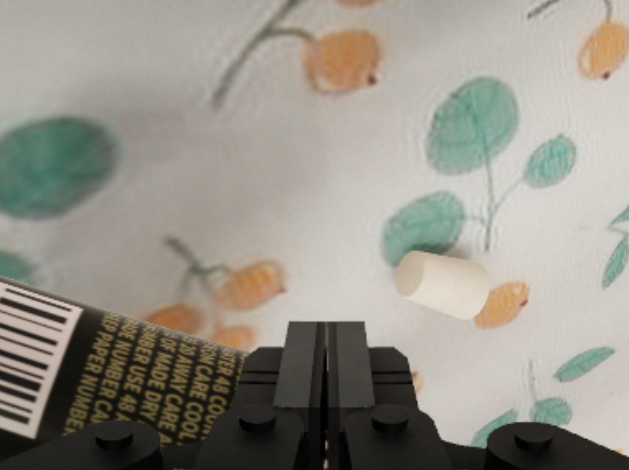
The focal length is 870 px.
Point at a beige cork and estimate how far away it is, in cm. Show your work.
Location: (449, 292)
Edge pixels: (399, 264), (486, 297)
Size in pixels = sqrt((486 - 399)^2 + (297 - 264)^2) = 93 px
Real size ≈ 3.1 cm
Distance from the camera = focal length * real size / size in pixels = 870 * 3.1 / 93 = 29.0 cm
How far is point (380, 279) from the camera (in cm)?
28.8
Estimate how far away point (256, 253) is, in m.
0.26
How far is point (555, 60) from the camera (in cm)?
26.0
